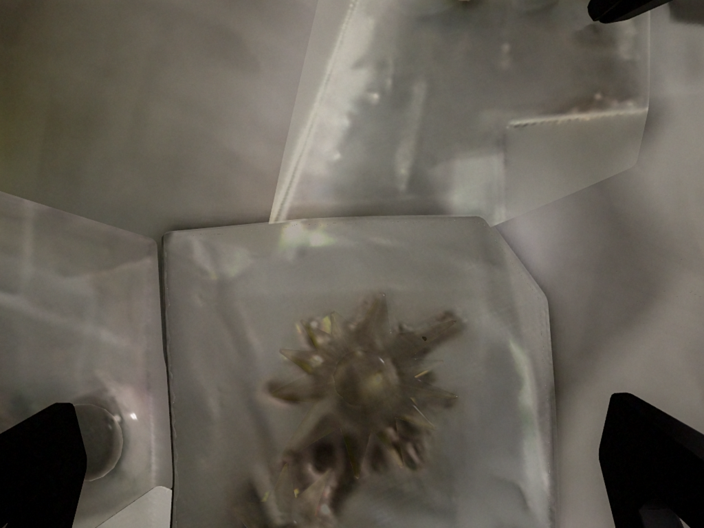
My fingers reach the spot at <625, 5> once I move 5.3 cm to the right, 6.0 cm up and 4.7 cm forward.
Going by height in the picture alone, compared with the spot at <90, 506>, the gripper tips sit higher.
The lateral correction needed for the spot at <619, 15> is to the right.
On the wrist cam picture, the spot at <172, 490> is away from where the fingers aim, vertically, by 2.0 cm down.
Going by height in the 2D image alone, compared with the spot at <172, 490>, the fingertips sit higher.
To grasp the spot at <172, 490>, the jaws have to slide left.
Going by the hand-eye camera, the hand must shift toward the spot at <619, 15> up.
